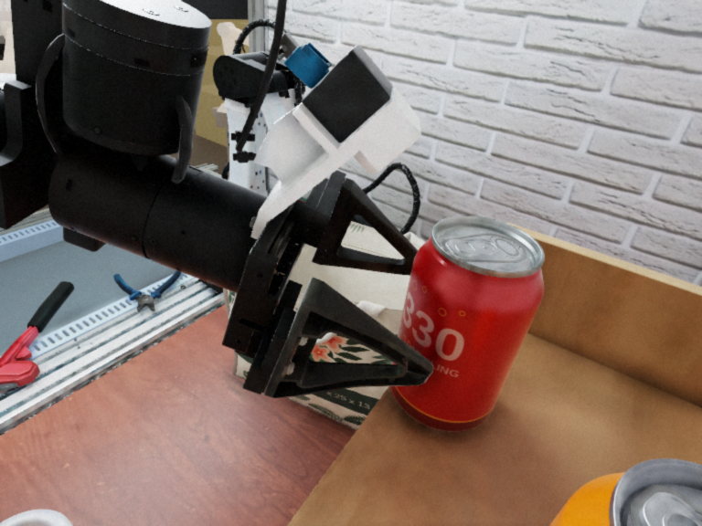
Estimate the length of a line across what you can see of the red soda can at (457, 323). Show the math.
Actual span ≈ 12.1 cm
Opposite edges: (415, 419), (503, 222)
Span in pixels = sqrt((503 - 415)^2 + (419 - 222)^2) = 216 px
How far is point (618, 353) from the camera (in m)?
0.297
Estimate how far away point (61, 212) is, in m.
0.209
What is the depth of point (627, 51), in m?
0.626
